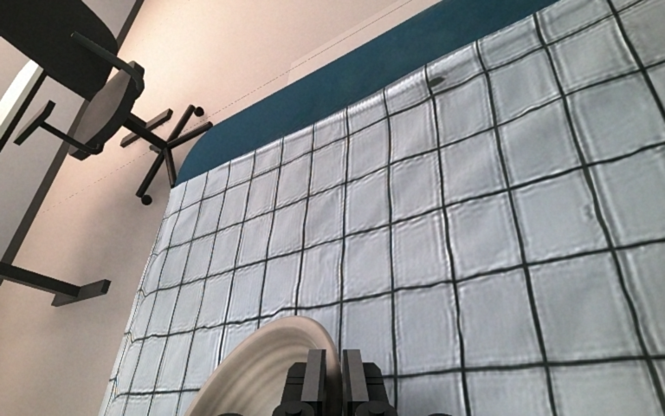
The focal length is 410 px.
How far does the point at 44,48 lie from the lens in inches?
61.19

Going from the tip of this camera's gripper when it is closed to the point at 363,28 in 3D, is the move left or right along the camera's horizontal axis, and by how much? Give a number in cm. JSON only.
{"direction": "right", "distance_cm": 13.2}

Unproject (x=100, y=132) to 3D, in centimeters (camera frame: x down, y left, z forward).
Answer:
(-33.2, 101.6, 181.1)

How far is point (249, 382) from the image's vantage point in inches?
9.24

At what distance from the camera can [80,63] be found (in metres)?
1.687

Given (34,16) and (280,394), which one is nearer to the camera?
(280,394)

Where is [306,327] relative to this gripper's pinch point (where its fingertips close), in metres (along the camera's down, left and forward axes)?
(-0.009, 0.013, 0.041)

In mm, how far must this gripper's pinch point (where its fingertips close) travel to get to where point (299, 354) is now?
64

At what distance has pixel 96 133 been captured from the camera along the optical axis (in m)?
1.815

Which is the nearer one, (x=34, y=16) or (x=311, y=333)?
(x=311, y=333)

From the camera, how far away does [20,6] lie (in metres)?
1.518

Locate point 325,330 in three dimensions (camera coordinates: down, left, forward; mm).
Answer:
(56, 3, 187)

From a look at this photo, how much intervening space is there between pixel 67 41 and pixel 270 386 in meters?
1.927

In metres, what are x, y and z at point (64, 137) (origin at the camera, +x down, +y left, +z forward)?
(-0.297, 1.127, 1.735)

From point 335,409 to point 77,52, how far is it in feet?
6.537

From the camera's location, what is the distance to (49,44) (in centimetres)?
158.0

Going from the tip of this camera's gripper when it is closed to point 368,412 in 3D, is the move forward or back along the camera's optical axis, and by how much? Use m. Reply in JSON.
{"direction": "back", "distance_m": 0.039}

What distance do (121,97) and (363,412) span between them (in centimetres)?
203.3

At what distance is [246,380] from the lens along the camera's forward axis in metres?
0.235

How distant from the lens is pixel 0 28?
142.0 cm

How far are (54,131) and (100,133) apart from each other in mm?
168

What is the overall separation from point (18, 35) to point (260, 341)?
5.866 feet

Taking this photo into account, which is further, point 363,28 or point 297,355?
point 363,28

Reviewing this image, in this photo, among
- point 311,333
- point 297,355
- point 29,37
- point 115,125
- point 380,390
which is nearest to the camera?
point 380,390

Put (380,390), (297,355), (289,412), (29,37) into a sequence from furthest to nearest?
(29,37) > (297,355) > (380,390) > (289,412)

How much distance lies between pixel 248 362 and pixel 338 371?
3.56 inches

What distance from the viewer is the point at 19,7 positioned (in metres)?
1.513
